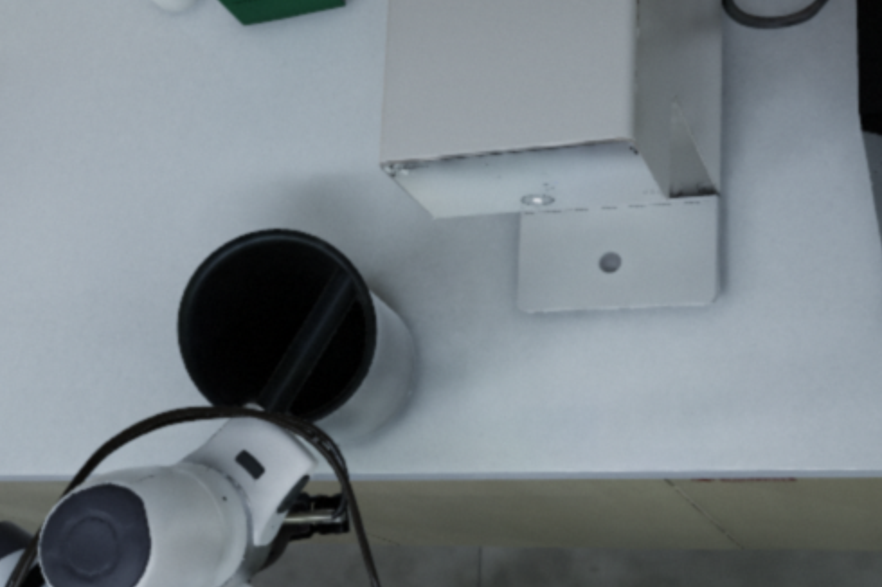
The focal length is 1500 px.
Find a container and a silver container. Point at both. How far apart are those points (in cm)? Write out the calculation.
Container: pixel (303, 355), depth ≈ 128.4 cm
Silver container: pixel (398, 362), depth ≈ 135.6 cm
Gap in the image plane ≈ 8.4 cm
Depth gap = 135.6 - 128.4 = 7.2 cm
Straight-line distance = √(gap in the image plane² + depth gap²) = √(8.4² + 7.2²) = 11.1 cm
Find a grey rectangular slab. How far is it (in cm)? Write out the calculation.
Location: (549, 272)
Edges: (520, 258), (714, 250)
Apparent size = √((714 - 520)² + (258 - 250)²) = 194 px
True size ≈ 17.2 cm
Distance = focal length · true size / apparent size = 1500 · 17.2 / 194 = 133.0 cm
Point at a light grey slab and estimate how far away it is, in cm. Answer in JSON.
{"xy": [717, 265], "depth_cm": 129.1}
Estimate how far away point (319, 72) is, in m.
1.508
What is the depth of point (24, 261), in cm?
159.7
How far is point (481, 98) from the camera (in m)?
1.005
